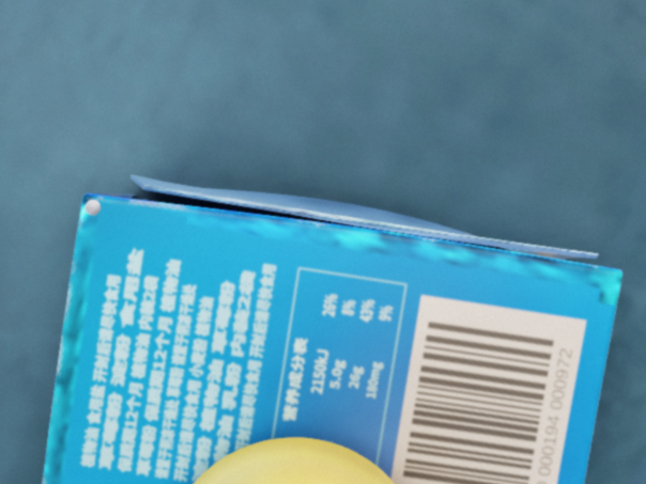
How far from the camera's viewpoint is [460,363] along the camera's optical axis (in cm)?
17.5

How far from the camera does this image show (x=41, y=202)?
0.711ft

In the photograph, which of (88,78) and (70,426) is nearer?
(70,426)

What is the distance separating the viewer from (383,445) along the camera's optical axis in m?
0.175

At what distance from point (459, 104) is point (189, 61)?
6.0cm

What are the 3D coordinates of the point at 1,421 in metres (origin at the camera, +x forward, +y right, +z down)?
(0.219, -0.072, 0.040)

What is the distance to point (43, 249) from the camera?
0.217 m

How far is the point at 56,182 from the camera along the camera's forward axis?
0.711ft

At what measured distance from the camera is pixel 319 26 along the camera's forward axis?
217 millimetres

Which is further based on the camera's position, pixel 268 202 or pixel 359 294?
pixel 268 202

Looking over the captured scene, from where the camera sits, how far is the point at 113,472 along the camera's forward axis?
17.4 cm

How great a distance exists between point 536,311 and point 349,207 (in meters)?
0.055

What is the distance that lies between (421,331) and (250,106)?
0.071m

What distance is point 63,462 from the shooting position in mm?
173

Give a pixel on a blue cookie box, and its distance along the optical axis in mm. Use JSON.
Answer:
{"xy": [532, 333], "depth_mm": 175}

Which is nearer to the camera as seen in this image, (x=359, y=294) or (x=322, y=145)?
(x=359, y=294)

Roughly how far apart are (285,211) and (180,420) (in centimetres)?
4.1

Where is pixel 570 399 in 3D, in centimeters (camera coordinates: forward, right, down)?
(17.6, 4.4, 2.8)
